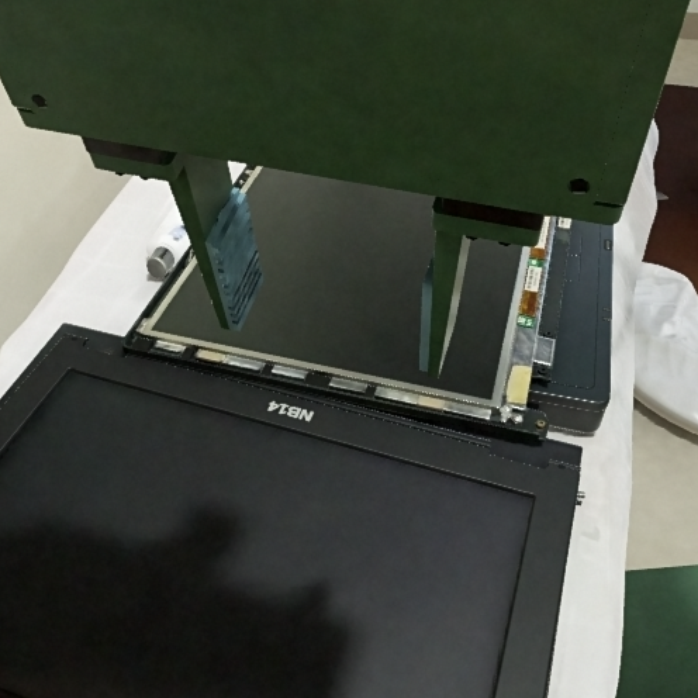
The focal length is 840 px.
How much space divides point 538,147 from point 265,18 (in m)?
0.062

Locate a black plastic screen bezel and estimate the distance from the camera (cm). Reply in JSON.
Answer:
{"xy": [538, 570], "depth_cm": 42.4}

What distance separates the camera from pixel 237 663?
386 millimetres

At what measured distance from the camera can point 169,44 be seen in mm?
181

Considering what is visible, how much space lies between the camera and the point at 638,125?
166 millimetres

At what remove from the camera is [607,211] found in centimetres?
18.6

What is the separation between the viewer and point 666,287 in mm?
1705

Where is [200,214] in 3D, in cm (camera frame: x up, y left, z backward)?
(4.0, 4.5, -24.6)

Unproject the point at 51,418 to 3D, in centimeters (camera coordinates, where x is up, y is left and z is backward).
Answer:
(-4.2, 18.0, -48.9)

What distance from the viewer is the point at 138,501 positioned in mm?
448

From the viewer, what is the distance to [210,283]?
0.892 feet

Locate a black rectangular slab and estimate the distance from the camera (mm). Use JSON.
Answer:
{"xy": [338, 686], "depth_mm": 381}

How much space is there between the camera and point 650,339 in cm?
158.6

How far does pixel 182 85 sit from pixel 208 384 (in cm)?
33.4

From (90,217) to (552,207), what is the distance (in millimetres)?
819
